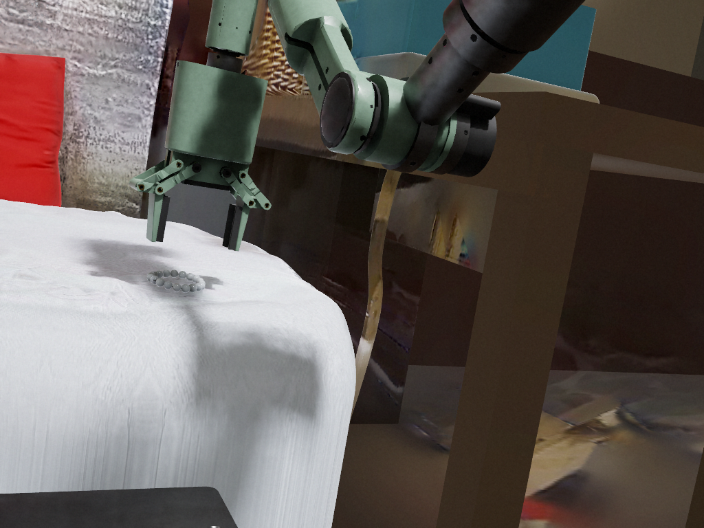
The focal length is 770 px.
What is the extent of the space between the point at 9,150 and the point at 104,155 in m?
0.258

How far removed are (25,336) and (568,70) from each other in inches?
33.04

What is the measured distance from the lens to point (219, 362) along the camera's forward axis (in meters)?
0.758

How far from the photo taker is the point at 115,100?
1733 mm

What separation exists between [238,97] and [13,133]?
0.916 metres

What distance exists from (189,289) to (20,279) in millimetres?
174

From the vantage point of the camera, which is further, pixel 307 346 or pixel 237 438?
pixel 307 346

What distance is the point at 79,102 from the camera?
1.712m

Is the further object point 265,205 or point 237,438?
point 265,205

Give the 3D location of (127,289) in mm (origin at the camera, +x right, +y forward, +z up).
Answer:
(-241, 831, -27)

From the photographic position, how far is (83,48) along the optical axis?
169.2cm

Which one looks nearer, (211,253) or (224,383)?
(224,383)

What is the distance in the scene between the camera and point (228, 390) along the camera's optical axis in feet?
2.459

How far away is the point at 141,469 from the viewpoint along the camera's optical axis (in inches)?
28.09

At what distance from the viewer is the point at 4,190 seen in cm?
147.2

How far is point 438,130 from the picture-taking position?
0.626 meters

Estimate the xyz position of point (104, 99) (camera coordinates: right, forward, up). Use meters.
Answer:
(-0.552, 1.725, 0.367)
